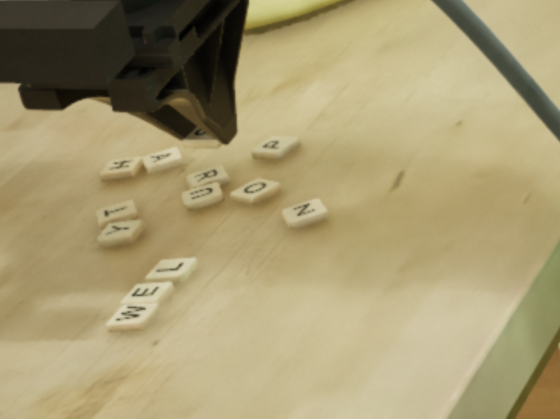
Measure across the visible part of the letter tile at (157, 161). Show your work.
Actual size ≈ 1.9 cm
Edge pixels: (144, 166), (180, 155)
Size in the image = sqrt((180 - 144)^2 + (166 - 155)^2) = 38 px
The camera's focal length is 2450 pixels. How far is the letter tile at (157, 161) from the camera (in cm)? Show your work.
Depth = focal length * actual size / size in the image = 2450 * 1.9 / 38 = 122.5 cm
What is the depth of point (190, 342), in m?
1.054
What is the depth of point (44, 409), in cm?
102.6
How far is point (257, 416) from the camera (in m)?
0.971
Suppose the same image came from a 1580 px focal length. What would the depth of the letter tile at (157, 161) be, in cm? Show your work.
Depth = focal length * actual size / size in the image = 1580 * 1.9 / 38 = 79.0 cm
